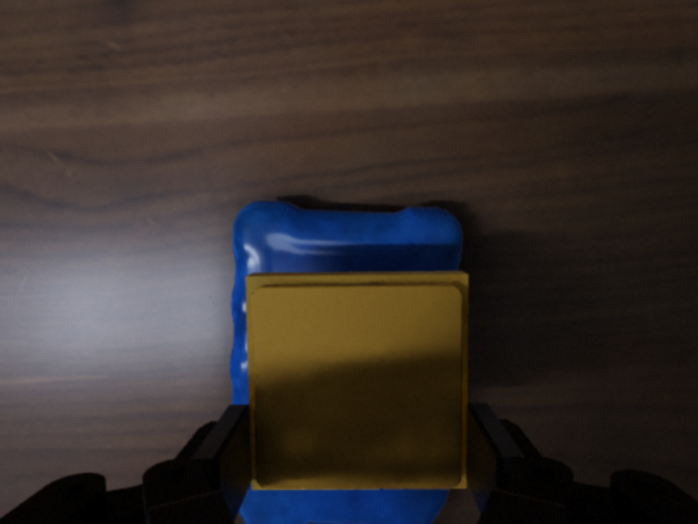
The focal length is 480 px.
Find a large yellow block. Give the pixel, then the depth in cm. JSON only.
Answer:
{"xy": [380, 381], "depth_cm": 13.6}

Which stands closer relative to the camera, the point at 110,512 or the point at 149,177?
the point at 110,512

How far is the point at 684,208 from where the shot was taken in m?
0.203

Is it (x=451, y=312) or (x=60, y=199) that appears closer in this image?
(x=451, y=312)

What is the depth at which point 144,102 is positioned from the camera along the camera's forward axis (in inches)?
7.92

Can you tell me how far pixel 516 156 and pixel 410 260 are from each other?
0.223 feet

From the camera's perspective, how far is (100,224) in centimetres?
20.5

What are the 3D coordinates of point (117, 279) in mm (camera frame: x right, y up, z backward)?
(-98, -7, -206)

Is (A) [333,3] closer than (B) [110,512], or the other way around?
(B) [110,512]

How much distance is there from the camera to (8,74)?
0.201 m

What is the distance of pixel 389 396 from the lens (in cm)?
13.6

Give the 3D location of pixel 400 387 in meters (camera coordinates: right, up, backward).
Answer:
(0.014, -0.035, -0.136)

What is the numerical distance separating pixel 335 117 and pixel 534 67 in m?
0.085

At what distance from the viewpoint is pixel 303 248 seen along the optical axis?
0.180 m

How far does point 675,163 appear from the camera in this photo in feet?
0.661

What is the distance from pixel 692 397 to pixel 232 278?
20.5 cm

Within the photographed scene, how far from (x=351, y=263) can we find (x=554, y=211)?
0.092m

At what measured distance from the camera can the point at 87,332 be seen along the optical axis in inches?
8.19
